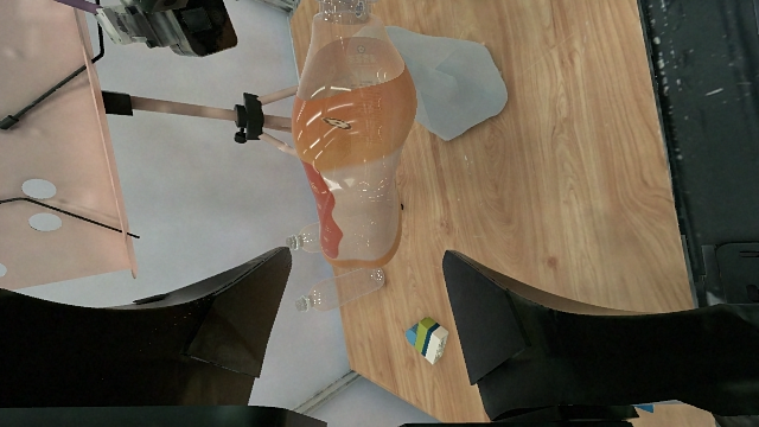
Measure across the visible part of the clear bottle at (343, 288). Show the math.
Real size ≈ 20.2 cm
Endpoints: (295, 305), (384, 275)
Size in the image = sqrt((384 - 295)^2 + (305 - 275)^2) = 94 px
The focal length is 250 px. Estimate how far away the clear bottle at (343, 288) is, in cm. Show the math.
Depth = focal length * real size / size in the image = 250 * 20.2 / 94 = 53.7 cm
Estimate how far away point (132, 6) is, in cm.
14.5
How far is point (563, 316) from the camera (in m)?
0.063
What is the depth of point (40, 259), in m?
0.278
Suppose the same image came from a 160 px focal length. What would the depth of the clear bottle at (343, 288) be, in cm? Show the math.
Depth = focal length * real size / size in the image = 160 * 20.2 / 94 = 34.4 cm
